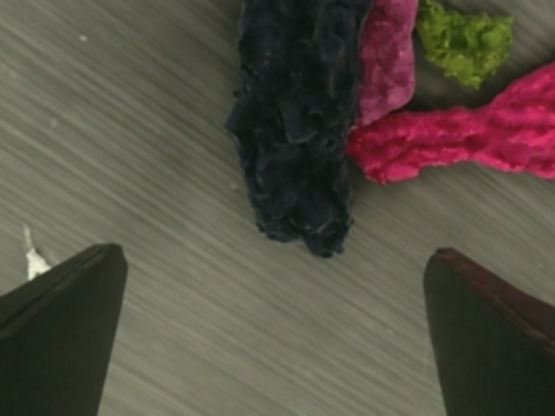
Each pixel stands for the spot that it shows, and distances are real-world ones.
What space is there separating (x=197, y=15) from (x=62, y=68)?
48 mm

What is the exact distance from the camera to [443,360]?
131mm

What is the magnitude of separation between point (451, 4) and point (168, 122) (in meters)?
0.101

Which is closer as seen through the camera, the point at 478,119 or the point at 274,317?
the point at 478,119

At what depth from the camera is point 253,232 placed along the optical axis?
0.221 meters

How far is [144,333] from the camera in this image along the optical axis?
23.6cm

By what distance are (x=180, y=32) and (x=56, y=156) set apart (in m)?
0.062

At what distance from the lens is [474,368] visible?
0.111m

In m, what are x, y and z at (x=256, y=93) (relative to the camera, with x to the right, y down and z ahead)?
(-0.006, -0.034, 0.184)

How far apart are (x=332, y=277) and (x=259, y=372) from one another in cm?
5.0

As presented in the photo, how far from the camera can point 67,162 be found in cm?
21.7

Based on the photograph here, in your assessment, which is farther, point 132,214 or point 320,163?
point 132,214

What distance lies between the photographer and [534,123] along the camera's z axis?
0.631 feet

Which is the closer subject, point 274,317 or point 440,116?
point 440,116

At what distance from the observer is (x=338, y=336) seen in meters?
0.232

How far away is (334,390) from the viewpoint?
0.239 metres

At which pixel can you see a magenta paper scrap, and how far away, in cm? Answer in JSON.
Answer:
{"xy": [552, 116], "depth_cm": 18.7}

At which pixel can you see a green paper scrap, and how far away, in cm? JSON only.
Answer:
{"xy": [476, 57], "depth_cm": 18.8}

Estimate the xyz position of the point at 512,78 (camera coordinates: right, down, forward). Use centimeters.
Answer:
(7.8, -4.3, 20.1)
